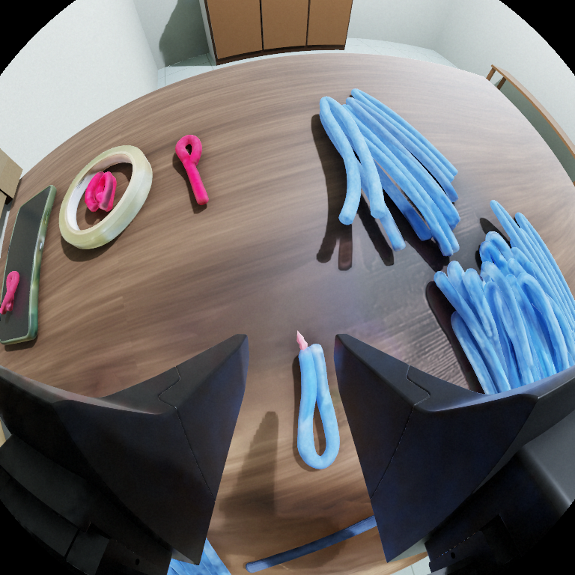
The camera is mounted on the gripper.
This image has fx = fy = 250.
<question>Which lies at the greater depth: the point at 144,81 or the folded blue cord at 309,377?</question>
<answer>The point at 144,81.</answer>
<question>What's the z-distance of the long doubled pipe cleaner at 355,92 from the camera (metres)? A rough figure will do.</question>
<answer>Estimated at 0.19 metres.</answer>
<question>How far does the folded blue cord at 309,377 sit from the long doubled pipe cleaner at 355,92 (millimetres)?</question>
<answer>Close to 263 millimetres.</answer>
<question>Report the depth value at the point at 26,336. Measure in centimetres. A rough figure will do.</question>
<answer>That's 12 centimetres.</answer>
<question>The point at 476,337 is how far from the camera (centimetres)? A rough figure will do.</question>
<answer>About 12 centimetres.</answer>
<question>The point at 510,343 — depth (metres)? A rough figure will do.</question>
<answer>Somewhere near 0.12 metres.</answer>
